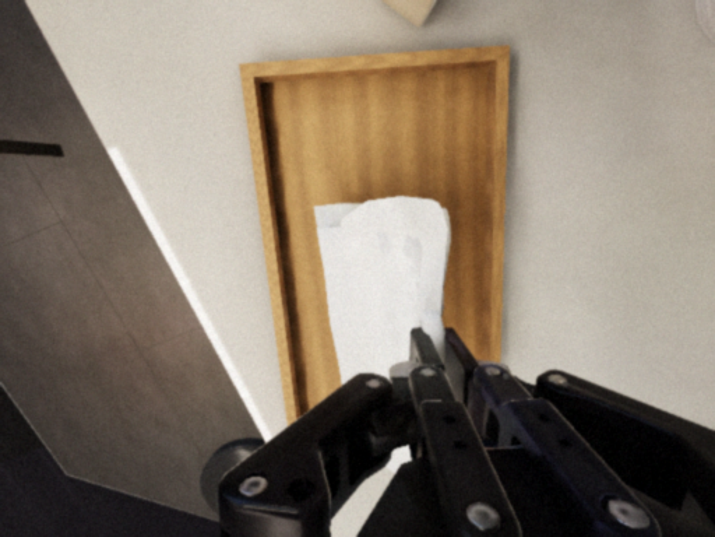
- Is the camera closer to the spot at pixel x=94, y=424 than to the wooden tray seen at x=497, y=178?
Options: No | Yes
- No
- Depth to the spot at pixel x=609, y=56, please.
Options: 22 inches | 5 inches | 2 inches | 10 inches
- 10 inches
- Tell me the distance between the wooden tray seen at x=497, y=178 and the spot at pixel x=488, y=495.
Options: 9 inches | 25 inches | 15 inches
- 9 inches
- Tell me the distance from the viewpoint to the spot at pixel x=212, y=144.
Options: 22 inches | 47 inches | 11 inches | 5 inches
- 11 inches
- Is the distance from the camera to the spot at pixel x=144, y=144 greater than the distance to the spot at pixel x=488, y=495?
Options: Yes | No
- Yes
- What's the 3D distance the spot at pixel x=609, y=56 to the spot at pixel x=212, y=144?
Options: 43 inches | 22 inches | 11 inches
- 11 inches
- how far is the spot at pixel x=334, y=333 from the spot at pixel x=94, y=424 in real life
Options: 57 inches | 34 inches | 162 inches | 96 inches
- 57 inches
